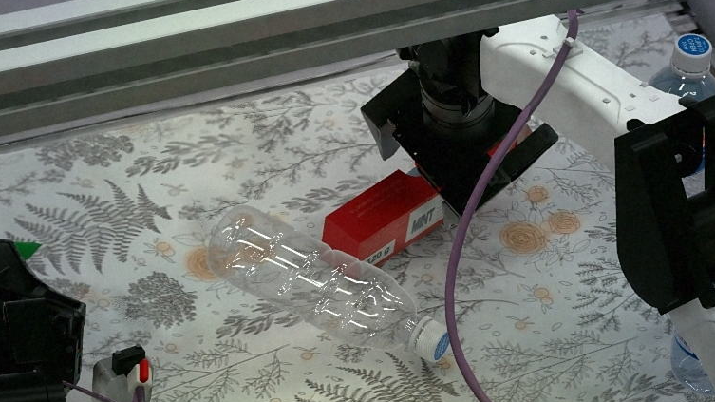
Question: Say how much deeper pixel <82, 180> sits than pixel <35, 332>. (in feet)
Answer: It's 2.0 feet farther away.

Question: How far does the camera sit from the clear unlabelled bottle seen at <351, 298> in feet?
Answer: Maybe 7.4 feet.

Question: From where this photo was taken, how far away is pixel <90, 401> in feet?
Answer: It's about 7.4 feet away.

